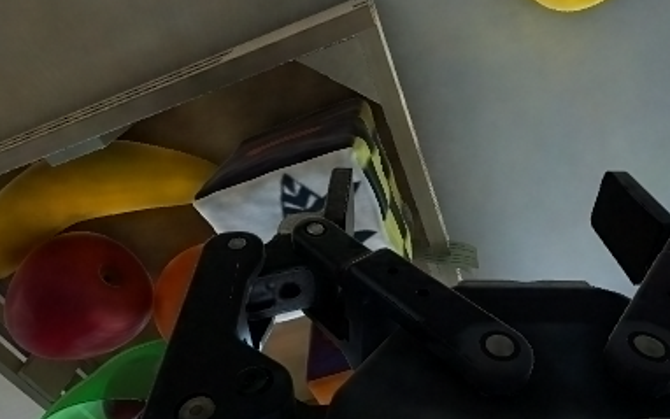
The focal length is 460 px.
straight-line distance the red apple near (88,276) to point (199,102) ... 114 mm
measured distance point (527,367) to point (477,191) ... 224 mm
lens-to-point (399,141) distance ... 216 mm
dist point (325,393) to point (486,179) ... 163 mm
